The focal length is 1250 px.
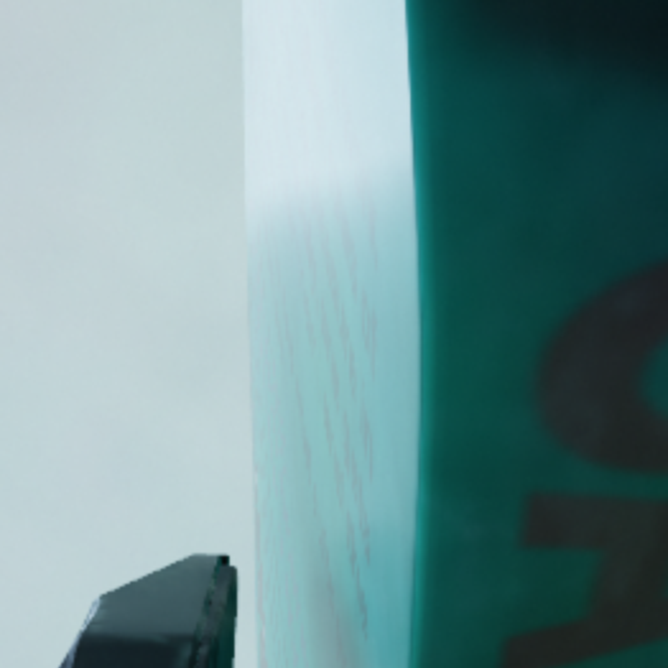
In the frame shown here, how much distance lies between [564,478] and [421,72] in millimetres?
18

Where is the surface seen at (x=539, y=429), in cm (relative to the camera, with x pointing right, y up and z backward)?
(0.8, -0.4, -4.7)

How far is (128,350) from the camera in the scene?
52.06 inches

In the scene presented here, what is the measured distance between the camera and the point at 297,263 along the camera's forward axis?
9.9 centimetres

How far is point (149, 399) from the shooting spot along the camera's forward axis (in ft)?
4.496

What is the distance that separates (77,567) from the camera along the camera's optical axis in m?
1.533

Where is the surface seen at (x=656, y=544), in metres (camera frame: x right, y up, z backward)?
(0.013, -0.009, -0.052)

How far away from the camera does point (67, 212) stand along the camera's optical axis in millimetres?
1203

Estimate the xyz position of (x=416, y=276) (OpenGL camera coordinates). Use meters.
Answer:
(0.003, 0.002, -0.043)

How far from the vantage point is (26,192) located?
118.4cm

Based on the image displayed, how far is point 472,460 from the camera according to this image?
0.048 m

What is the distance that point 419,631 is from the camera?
53 millimetres

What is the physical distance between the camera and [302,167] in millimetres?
89
